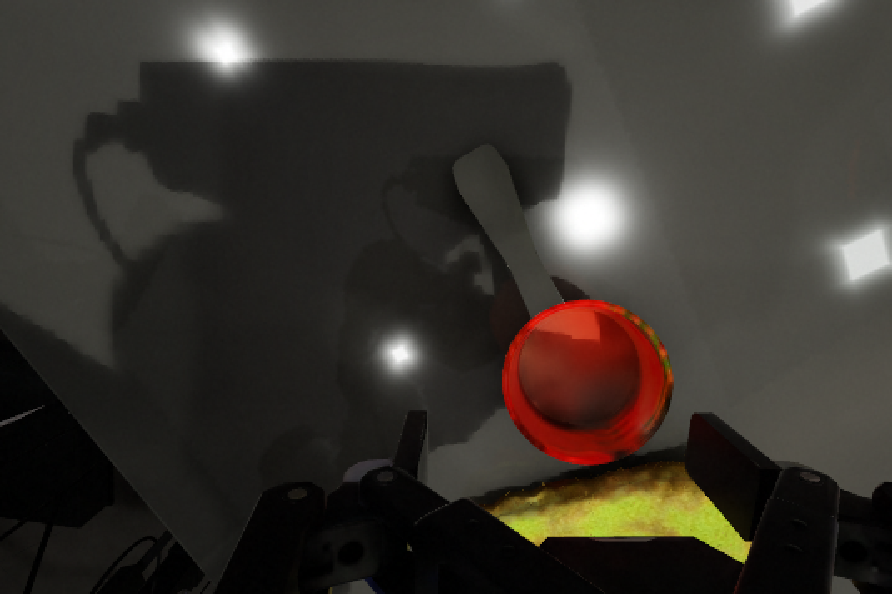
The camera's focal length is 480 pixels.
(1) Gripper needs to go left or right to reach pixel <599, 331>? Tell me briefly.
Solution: It's right for pixel <599, 331>.
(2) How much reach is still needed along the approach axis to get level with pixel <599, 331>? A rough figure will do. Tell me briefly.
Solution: 4 cm in the pointing direction.
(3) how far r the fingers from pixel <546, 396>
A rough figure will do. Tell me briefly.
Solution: About 3 cm from pixel <546, 396>.
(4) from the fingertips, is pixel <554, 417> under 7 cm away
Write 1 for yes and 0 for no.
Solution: 1
